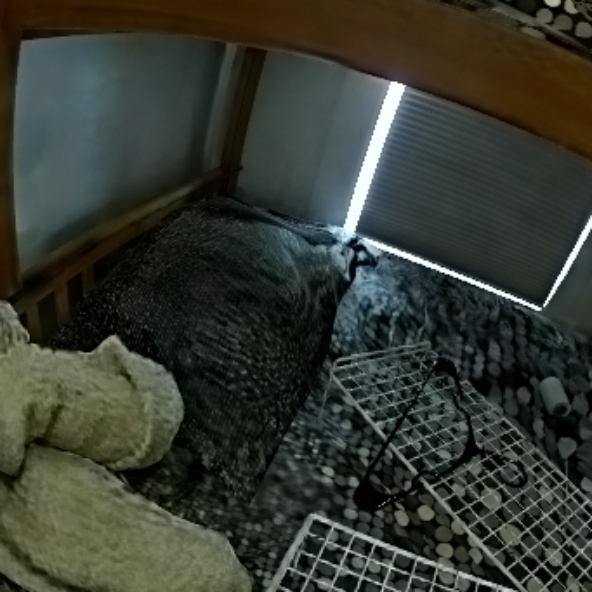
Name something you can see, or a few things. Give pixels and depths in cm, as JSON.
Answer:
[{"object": "beige blanket", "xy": [136, 558], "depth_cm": 56.3}, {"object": "black coat hanger", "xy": [363, 502], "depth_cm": 56.1}, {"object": "speckled pillow", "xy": [266, 328], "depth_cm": 89.7}]

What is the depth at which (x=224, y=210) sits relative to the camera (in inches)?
52.66

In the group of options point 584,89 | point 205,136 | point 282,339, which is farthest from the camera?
point 205,136

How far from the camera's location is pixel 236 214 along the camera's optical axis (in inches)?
51.79

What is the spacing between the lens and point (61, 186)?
1.094m

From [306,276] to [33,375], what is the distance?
69.2 centimetres

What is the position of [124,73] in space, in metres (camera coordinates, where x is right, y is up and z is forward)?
(-0.483, 0.586, 1.131)

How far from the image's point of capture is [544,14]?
363 millimetres

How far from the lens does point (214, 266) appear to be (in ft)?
3.519

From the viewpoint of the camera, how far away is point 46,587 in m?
0.511

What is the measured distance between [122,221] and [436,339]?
2.912 ft

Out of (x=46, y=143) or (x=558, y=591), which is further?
(x=46, y=143)

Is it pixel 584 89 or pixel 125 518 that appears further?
pixel 125 518

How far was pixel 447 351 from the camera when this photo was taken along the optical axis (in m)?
1.181

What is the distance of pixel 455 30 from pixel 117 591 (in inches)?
29.72

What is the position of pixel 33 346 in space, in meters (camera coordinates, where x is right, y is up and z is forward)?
(-0.443, -0.058, 0.718)

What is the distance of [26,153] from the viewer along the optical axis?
0.941m

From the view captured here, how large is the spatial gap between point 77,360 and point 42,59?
65.1cm
